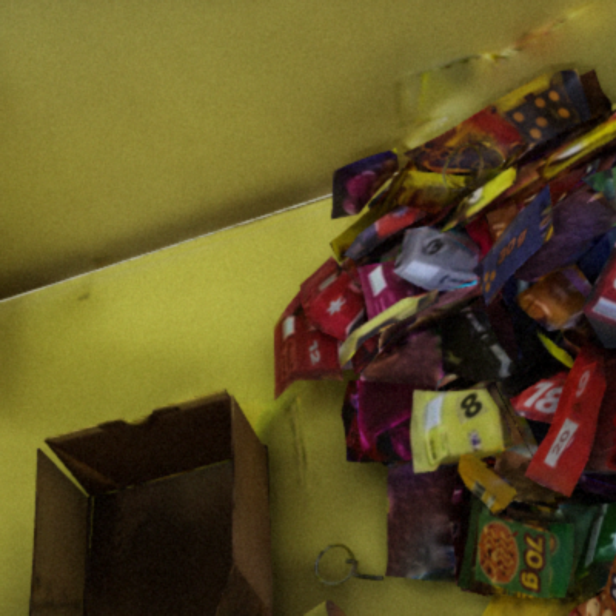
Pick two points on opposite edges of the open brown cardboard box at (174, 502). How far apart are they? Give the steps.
Real size ≈ 12.4 cm
Edge pixels: (35, 502), (269, 502)
Size in the image = 269 − 35 = 234 px
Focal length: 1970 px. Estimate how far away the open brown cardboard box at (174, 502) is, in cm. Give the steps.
Depth = focal length × real size / size in the image = 1970 × 12.4 / 234 = 104.4 cm
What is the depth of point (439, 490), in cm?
100.9
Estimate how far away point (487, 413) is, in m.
0.983
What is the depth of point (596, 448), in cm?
94.5
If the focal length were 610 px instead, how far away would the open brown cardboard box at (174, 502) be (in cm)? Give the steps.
Depth = focal length × real size / size in the image = 610 × 12.4 / 234 = 32.3 cm
